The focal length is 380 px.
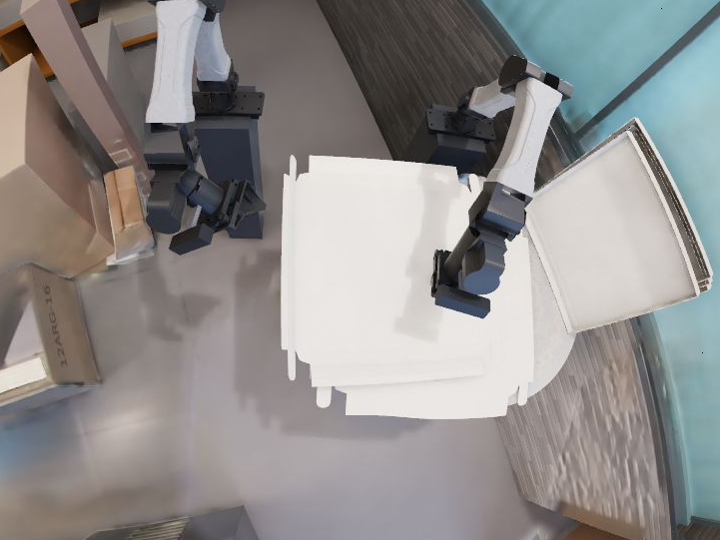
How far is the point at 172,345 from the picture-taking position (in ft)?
4.483

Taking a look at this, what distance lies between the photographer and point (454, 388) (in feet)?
2.438

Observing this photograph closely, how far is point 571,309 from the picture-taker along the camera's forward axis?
2.761 feet

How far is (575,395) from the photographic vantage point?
100.7 centimetres

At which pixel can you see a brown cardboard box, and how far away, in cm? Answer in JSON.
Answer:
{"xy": [119, 190], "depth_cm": 116.0}

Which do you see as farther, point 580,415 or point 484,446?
point 484,446

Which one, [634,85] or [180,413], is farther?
[180,413]

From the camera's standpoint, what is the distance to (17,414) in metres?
1.110

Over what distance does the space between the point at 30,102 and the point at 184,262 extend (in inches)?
35.14

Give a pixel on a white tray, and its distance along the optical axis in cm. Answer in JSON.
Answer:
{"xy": [578, 225], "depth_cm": 77.5}

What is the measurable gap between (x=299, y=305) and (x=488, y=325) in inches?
16.18

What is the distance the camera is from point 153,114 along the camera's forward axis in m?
0.443

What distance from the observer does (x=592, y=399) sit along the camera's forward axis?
3.067ft

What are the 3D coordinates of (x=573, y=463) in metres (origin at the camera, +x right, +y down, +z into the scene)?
(0.749, 0.682, 1.059)

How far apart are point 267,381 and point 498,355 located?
3.126 feet

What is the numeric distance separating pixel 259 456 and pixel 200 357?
45.5 cm

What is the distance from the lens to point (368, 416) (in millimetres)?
1449

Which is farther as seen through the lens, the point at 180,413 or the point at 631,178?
the point at 180,413

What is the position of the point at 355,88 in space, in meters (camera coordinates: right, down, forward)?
(-0.027, -0.973, 1.863)
